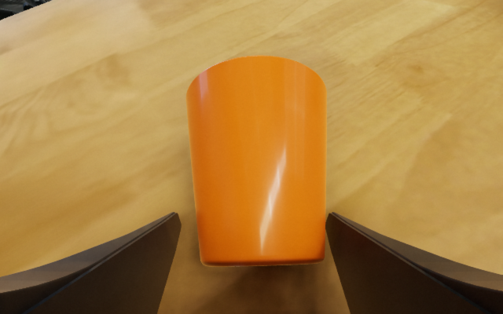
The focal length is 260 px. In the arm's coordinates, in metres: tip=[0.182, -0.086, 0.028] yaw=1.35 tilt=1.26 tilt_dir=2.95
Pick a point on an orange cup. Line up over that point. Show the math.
Orange cup: at (265, 100)
Spot straight below the gripper: (255, 228)
Error right in the picture ≈ 0.009 m
Error up in the picture ≈ 0.034 m
Picture right, in the arm's axes = (cos(yaw), sin(yaw)) = (cos(1.35), sin(1.35)) = (0.219, 0.976)
Picture up, in the arm's axes = (-sin(yaw), cos(yaw)) = (-0.976, 0.219)
Move = error right · picture right + error up · picture up = 0.009 · (0.219, 0.976) + 0.034 · (-0.976, 0.219) = (-0.031, 0.016) m
New position = tip + move = (0.182, -0.086) + (-0.031, 0.016) = (0.151, -0.070) m
Length of the move = √((-0.031)² + 0.016²) = 0.035 m
Lined up before moving (within 0.02 m)? 0.035 ≥ 0.02, so no
